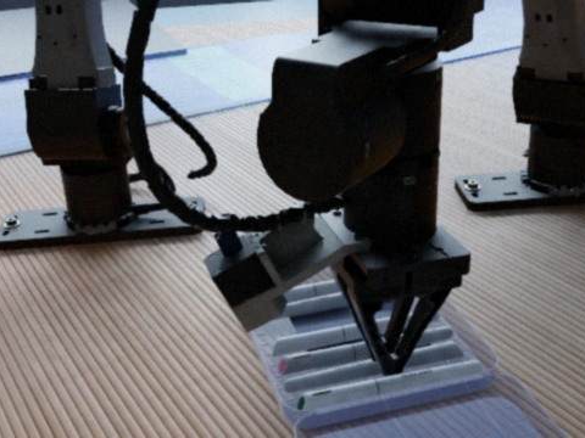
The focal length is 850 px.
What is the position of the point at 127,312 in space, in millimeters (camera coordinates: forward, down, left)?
(702, 76, 135)

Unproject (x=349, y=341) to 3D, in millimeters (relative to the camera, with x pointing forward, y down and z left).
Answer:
(640, 92, -43)

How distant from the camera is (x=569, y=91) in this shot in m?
0.762

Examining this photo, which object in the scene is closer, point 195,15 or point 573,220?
point 573,220

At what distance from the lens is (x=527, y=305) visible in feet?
2.212

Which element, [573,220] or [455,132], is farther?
[455,132]

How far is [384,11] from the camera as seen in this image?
1.496 feet

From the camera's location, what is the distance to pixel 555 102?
78.0 centimetres

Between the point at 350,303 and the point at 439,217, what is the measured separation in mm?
303

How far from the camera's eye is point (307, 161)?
1.384 ft

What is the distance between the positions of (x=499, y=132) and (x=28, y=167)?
0.565 metres

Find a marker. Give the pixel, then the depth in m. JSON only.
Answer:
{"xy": [312, 380], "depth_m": 0.582}

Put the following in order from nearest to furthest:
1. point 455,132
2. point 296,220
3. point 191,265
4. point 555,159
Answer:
1. point 296,220
2. point 191,265
3. point 555,159
4. point 455,132

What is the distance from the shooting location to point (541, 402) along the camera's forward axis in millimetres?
565

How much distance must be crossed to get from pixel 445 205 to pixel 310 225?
1.226ft

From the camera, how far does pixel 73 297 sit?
0.730 m

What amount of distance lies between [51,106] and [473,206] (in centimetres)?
40.6

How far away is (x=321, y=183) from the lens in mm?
422
